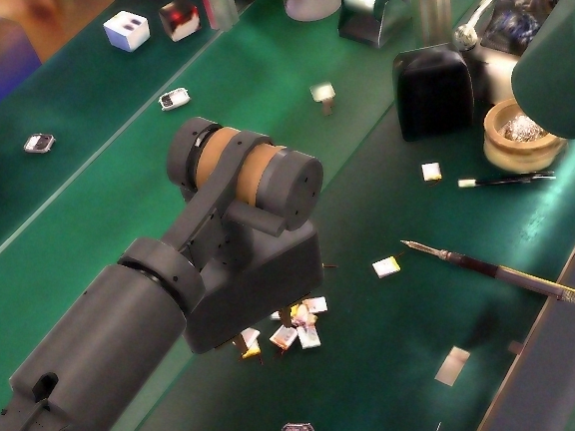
Is it the case that the small white casing at 175,99 lies farther from the camera than the soldering iron at 534,281?
yes

Camera-to-spot at 446,215 range (centimeters)?
98.8

whether the black box at 426,96 is farther from the viewer than the white charger at 134,28
no

Distance of the dark red block at 183,12 from the lens (centimeters)?
132.6

